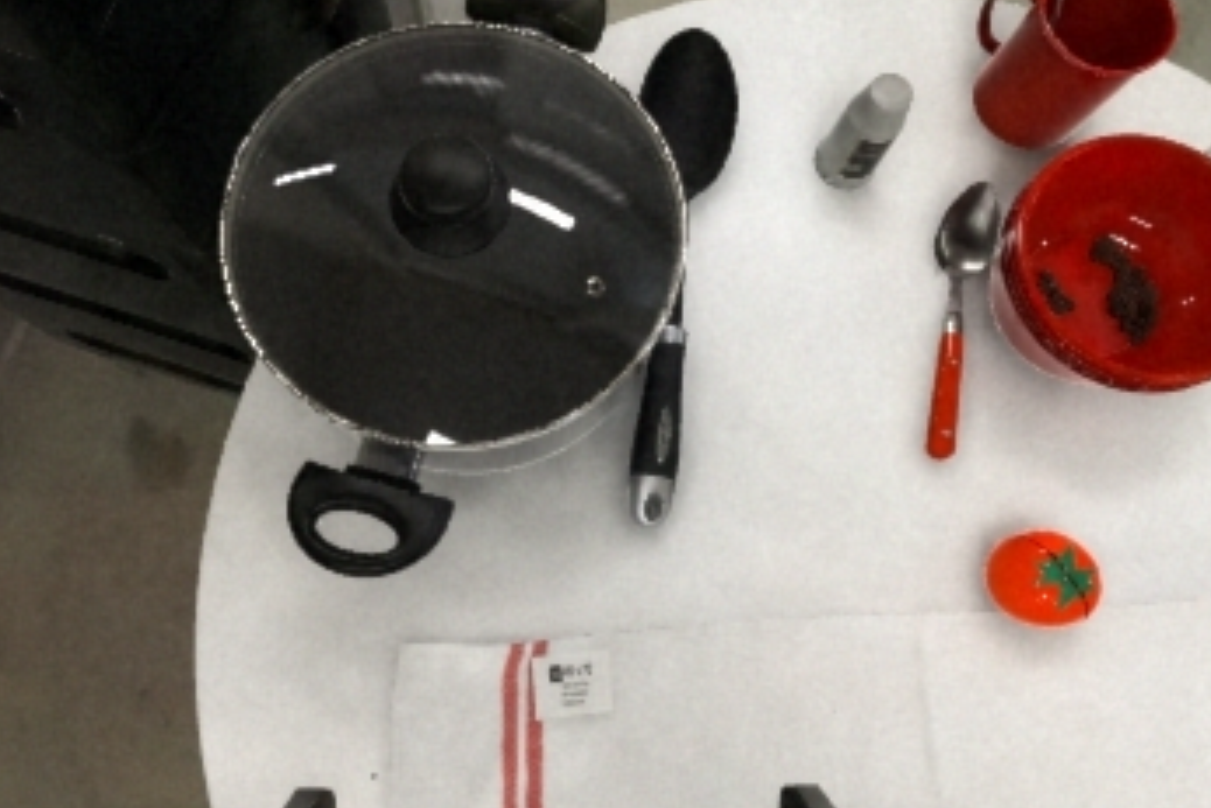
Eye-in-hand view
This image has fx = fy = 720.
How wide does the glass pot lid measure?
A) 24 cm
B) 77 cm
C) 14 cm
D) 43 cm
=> A
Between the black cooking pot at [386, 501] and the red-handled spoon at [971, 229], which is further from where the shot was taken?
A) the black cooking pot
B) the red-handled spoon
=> B
